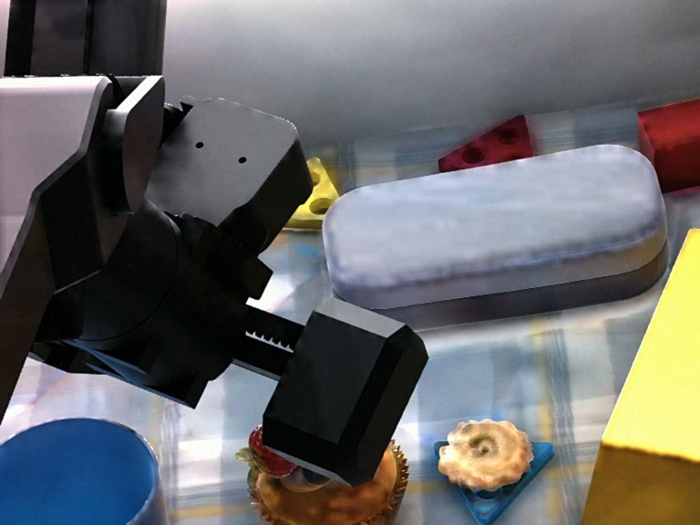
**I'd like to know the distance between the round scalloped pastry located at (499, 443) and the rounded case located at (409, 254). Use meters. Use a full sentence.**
The round scalloped pastry located at (499, 443) and the rounded case located at (409, 254) sit about 0.11 meters from each other.

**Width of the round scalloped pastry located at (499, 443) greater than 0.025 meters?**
Yes.

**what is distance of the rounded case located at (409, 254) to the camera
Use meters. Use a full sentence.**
The image puts the rounded case located at (409, 254) at a depth of 1.36 meters.

